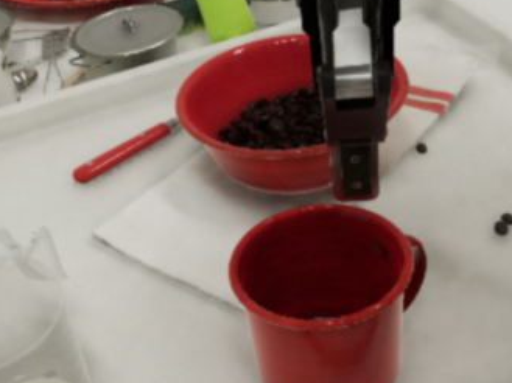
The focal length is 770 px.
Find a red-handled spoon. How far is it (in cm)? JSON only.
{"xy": [112, 154], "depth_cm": 59.8}
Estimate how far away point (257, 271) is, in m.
0.41
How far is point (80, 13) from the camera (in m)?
0.84
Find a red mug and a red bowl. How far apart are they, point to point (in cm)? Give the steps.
Red mug: at (307, 274), depth ≈ 43.7 cm
Red bowl: at (213, 92), depth ≈ 58.4 cm
Offset across the image ≈ 15.5 cm
Depth offset = 58.4 - 43.7 = 14.7 cm
Straight-line distance = √(offset across the image² + depth offset²) = √(15.5² + 14.7²) = 21.4 cm
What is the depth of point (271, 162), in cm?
50.2
